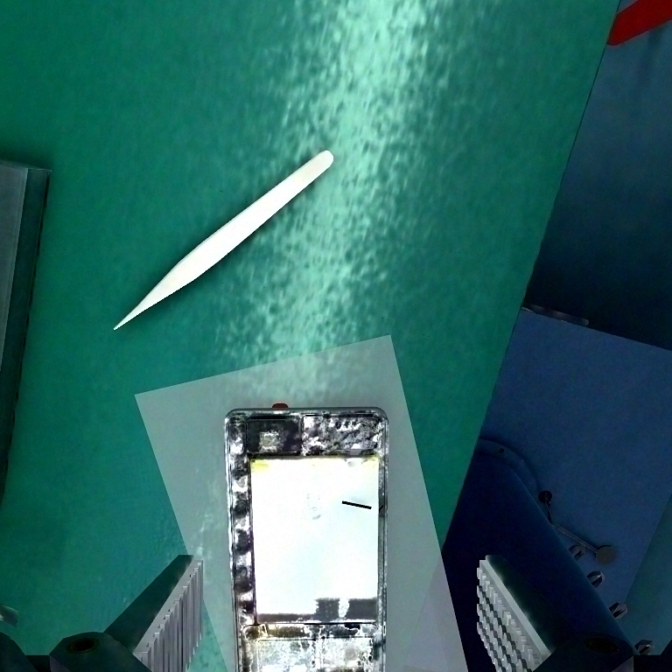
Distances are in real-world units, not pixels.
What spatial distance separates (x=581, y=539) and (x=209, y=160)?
2.529 feet

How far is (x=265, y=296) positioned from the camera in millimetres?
274

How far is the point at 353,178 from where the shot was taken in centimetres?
26.3

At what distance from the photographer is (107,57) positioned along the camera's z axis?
0.821ft

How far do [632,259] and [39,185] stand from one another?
0.972 metres

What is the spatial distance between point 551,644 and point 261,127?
21.4 centimetres

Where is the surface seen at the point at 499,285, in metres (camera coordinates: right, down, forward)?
(0.073, -0.023, 0.275)

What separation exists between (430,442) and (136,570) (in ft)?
0.520

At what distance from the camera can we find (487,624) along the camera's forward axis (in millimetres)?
163

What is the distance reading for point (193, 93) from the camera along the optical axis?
254 mm

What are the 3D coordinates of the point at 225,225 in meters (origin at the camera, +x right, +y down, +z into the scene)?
(-0.047, -0.047, 0.261)

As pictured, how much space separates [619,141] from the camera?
965 millimetres

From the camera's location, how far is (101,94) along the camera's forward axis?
0.254 metres

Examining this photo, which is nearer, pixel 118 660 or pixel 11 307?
pixel 118 660

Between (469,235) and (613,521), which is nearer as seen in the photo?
(469,235)

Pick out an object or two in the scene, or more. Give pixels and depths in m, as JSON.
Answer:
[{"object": "opened phone", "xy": [298, 604], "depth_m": 0.299}, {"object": "tweezers", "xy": [256, 217], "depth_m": 0.261}]

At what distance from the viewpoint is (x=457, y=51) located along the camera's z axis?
252mm

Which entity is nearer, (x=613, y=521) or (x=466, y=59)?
(x=466, y=59)
